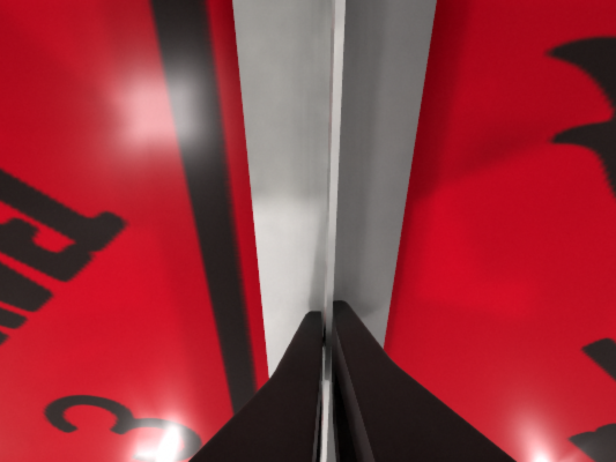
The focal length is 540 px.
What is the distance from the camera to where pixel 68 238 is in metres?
0.134

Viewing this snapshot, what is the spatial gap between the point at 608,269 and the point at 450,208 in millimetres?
50

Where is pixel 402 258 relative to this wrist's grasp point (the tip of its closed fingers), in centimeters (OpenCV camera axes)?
(2.0, -1.5, 1.7)

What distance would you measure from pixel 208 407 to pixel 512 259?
11.8 cm

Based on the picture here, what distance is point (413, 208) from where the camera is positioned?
12.8cm

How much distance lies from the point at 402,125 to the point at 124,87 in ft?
0.181

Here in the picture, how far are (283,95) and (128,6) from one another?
3.5 centimetres

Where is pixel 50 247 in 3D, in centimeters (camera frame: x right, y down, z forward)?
(-6.5, 0.4, 13.6)

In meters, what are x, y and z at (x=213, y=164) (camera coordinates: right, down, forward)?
(-0.021, -0.015, 0.119)

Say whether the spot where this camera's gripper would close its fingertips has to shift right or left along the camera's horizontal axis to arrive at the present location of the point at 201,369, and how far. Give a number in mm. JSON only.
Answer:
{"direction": "left", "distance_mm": 39}

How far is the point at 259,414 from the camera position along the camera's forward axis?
0.242ft

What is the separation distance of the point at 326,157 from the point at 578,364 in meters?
0.128

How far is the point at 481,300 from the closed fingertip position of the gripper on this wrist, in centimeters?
5.3

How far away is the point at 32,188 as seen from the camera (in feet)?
0.403

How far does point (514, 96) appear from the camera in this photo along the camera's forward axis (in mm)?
107

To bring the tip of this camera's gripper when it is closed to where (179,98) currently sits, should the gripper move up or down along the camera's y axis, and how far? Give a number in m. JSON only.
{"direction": "up", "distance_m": 0.048}

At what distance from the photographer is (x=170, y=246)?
0.137 meters

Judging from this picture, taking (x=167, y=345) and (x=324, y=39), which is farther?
(x=167, y=345)

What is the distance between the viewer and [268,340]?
0.128 m

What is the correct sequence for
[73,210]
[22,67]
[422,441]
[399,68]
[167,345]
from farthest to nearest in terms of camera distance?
1. [167,345]
2. [73,210]
3. [22,67]
4. [399,68]
5. [422,441]

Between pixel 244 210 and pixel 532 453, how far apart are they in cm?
16.8

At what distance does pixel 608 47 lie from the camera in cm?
9.9

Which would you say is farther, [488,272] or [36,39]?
[488,272]

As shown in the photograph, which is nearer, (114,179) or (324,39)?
(324,39)

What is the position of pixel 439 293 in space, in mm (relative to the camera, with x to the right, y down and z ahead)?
(36, 17, 149)

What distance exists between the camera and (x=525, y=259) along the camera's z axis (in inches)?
5.48

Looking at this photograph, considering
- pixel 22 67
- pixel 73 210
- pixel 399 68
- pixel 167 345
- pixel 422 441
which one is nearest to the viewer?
pixel 422 441
